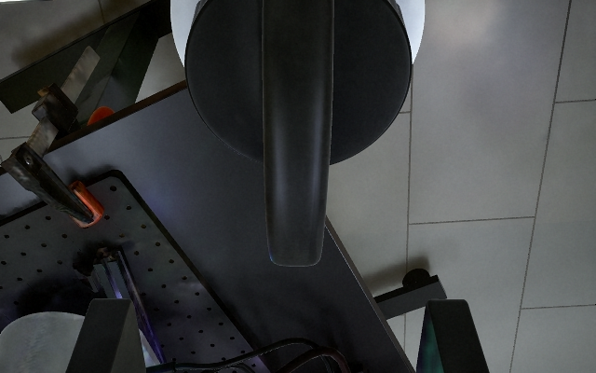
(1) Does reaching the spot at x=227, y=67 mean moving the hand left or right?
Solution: left
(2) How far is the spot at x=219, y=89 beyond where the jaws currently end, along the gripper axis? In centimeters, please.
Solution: roughly 9.3 cm
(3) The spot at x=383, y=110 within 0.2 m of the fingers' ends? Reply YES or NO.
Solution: YES
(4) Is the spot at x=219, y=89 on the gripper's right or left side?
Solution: left
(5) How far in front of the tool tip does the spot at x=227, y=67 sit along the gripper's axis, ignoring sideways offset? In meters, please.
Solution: roughly 0.093 m
